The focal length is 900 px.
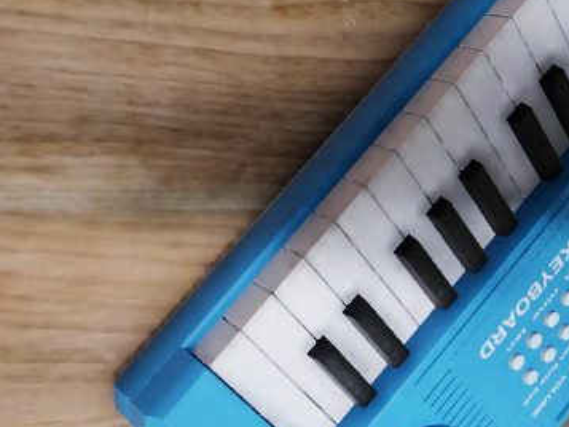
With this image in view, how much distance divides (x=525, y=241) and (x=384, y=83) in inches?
3.20

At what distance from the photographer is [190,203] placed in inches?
12.31

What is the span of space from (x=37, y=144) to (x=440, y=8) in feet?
0.547

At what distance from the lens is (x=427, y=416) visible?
346mm

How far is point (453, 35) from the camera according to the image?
0.335m

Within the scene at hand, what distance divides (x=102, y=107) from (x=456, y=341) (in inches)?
6.23

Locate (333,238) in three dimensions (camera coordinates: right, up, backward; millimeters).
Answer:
(17, -9, -311)

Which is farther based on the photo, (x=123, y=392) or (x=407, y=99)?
(x=407, y=99)

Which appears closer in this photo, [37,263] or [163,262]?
[37,263]

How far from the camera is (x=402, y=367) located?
339mm

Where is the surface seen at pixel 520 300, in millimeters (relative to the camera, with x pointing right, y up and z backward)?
(92, -34, -357)

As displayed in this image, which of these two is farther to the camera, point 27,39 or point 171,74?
point 171,74

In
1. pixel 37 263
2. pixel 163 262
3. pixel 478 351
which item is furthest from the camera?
pixel 478 351

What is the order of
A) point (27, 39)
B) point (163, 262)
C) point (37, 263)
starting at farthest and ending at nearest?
point (163, 262) → point (37, 263) → point (27, 39)

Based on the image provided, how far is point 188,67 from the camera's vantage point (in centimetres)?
29.8

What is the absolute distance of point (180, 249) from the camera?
316 mm

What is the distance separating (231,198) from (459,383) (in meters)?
0.116

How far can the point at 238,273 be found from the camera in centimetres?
31.2

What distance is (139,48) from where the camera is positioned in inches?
11.26

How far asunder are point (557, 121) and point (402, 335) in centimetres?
10.3

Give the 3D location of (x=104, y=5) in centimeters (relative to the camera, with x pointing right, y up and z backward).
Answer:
(-5.6, 6.4, -27.5)

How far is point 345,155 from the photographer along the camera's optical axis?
32.3 centimetres

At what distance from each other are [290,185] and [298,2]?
2.54 inches
